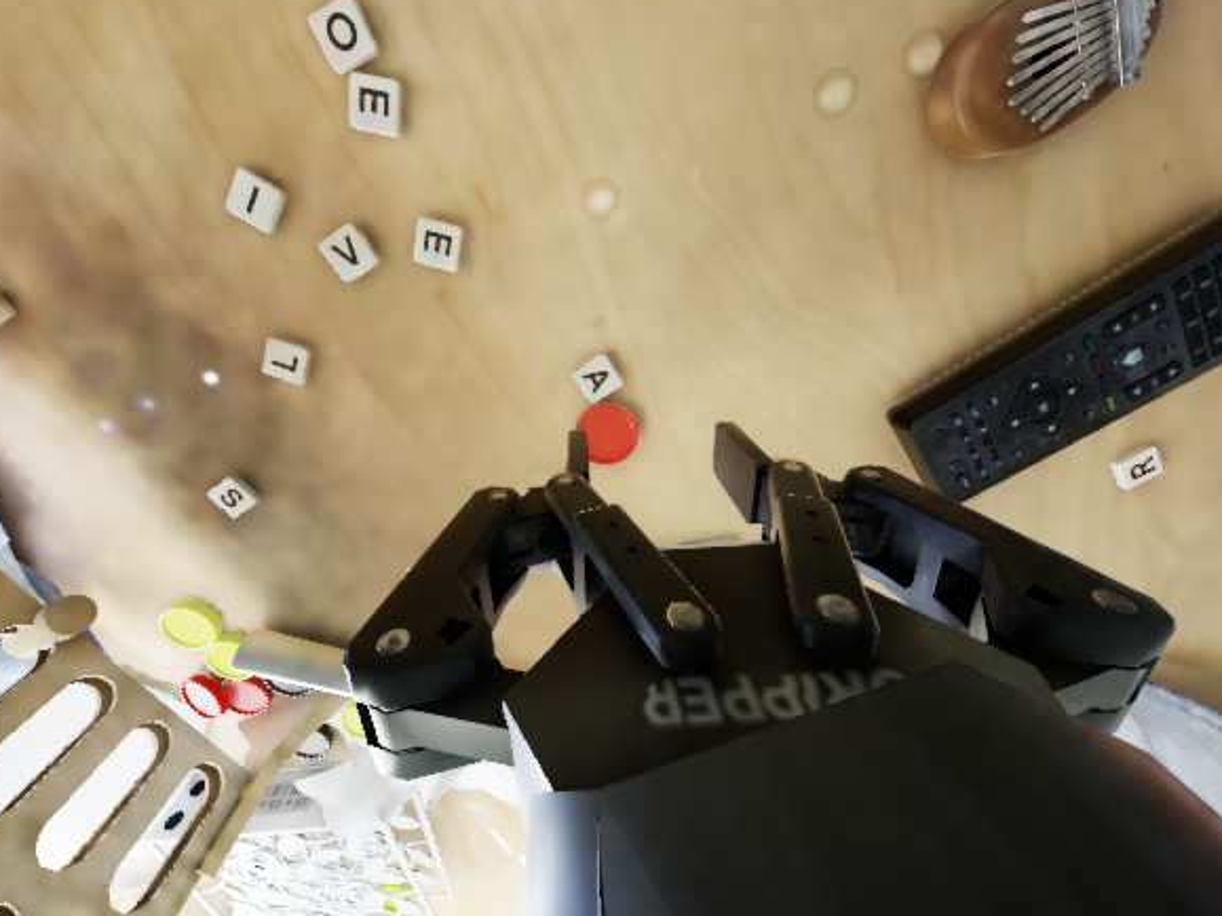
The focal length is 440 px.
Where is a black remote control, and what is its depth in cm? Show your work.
Pixel: (1176, 340)
Edge pixels: (1063, 303), (1129, 413)
Size in the image = √((1129 − 1063)² + (413 − 303)²) = 128 px
Physical size ≈ 5.6 cm
Distance from the camera = focal length × physical size ÷ size in the image = 440 × 5.6 ÷ 128 = 19.2 cm
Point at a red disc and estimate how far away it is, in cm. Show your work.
Pixel: (608, 433)
Edge pixels: (595, 405), (622, 462)
Size in the image = √((622 − 595)² + (462 − 405)²) = 63 px
Physical size ≈ 3.3 cm
Distance from the camera = focal length × physical size ÷ size in the image = 440 × 3.3 ÷ 63 = 23.0 cm
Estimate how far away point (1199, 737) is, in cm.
26.9
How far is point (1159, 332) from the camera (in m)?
0.180
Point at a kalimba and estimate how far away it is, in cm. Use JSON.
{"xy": [1009, 70], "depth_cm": 15.6}
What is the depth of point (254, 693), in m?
0.278
